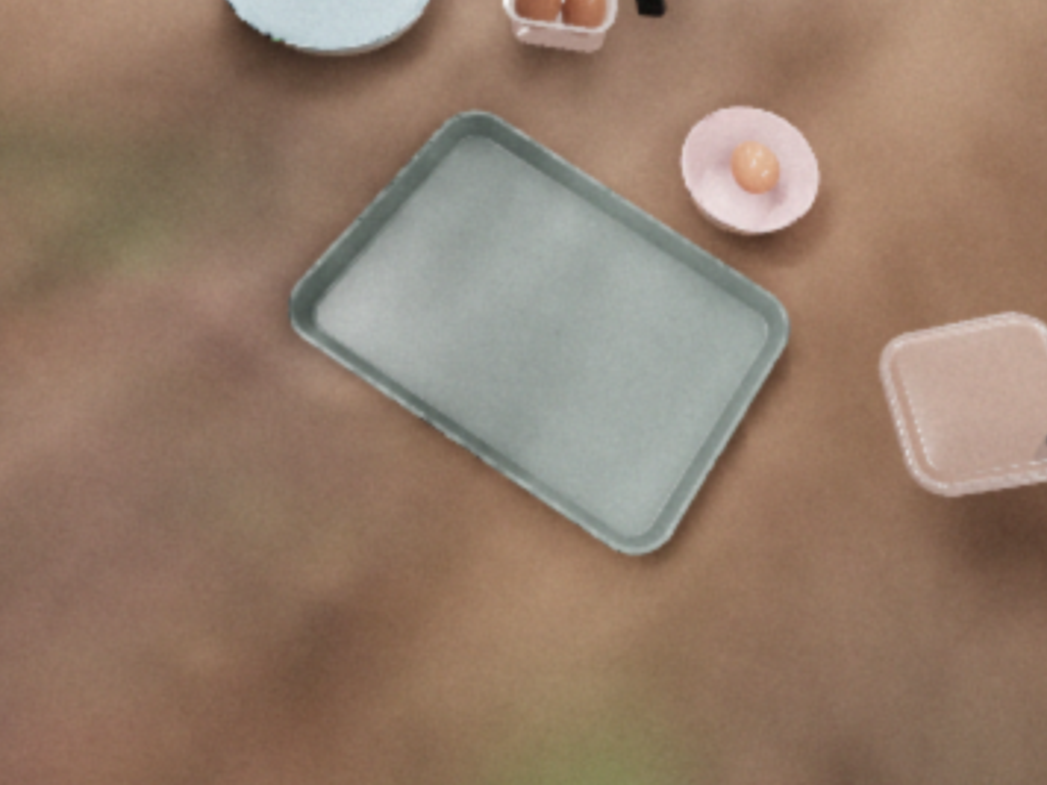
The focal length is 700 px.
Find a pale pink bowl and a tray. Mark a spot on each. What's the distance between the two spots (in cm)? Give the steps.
Pale pink bowl: at (795, 160), depth: about 62.1 cm
Tray: at (474, 289), depth: about 57.5 cm
Difference in the image plane: about 30.0 cm
Depth difference = 62.1 - 57.5 = 4.6 cm
Straight-line distance = sqrt(difference in the image plane^2 + depth difference^2) = sqrt(30.0^2 + 4.6^2) = 30.4 cm
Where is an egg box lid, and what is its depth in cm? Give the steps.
Pixel: (957, 424)
Edge pixels: (968, 320), (1002, 488)
Size in pixels = sqrt((1002 - 968)^2 + (488 - 320)^2) = 171 px
Actual size: about 10.2 cm
Depth = focal length * actual size / size in pixels = 700 * 10.2 / 171 = 41.8 cm
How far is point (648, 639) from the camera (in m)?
0.52
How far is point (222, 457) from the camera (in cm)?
51.4
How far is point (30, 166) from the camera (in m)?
0.56
